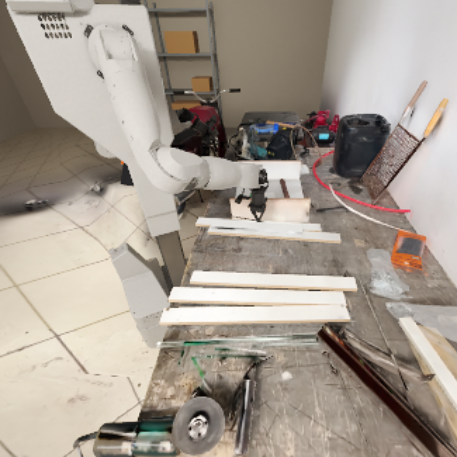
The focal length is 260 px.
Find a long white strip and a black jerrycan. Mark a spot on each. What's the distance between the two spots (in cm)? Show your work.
Long white strip: pixel (242, 281), depth ≈ 102.4 cm
Black jerrycan: pixel (352, 149), depth ≈ 162.5 cm
Offset across the image ≈ 99.3 cm
Depth offset = 162.5 - 102.4 = 60.1 cm
Total distance = sqrt(offset across the image^2 + depth offset^2) = sqrt(99.3^2 + 60.1^2) = 116.1 cm
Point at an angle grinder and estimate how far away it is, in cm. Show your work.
Position in the image: (168, 435)
Opposite edges: (94, 455), (224, 418)
Apparent size = sqrt((224 - 94)^2 + (455 - 418)^2) = 135 px
Physical size ≈ 29.6 cm
Distance from the camera = focal length * physical size / apparent size = 260 * 29.6 / 135 = 57.0 cm
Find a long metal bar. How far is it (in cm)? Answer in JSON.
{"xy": [377, 356], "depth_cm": 77.0}
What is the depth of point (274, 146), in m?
1.960
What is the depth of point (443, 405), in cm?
67.4
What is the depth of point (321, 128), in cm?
264.5
